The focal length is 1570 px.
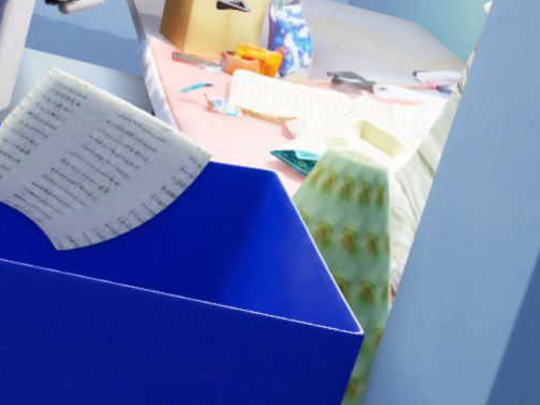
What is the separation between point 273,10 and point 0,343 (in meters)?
2.632

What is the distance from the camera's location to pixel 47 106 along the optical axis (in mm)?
2084

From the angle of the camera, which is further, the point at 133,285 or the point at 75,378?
the point at 133,285

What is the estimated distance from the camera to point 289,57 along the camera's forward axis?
4082mm

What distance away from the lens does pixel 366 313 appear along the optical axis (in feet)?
7.079

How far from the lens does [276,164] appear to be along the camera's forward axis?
3.238 metres

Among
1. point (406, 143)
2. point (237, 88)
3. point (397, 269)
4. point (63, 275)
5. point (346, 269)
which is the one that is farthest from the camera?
point (237, 88)

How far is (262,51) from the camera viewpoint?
4057 mm

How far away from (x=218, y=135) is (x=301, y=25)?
0.884m

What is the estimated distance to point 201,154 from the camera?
2.146m

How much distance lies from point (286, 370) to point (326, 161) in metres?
0.579

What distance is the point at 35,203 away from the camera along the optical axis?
83.71 inches

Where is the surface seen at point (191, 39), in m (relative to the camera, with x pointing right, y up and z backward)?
(-0.205, 0.423, -4.056)

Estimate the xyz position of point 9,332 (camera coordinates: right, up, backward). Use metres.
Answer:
(-0.260, -0.130, -1.558)

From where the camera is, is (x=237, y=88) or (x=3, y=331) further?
(x=237, y=88)

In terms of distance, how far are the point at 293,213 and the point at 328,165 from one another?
14.6 cm

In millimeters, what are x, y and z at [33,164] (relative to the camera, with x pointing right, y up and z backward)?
(-320, 52, -2107)

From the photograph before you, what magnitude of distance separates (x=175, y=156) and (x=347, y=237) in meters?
0.258

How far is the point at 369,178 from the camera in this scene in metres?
2.131

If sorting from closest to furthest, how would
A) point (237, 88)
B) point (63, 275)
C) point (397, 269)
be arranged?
point (63, 275), point (397, 269), point (237, 88)

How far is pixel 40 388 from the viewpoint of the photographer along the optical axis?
158.1 centimetres

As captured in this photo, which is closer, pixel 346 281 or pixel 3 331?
pixel 3 331
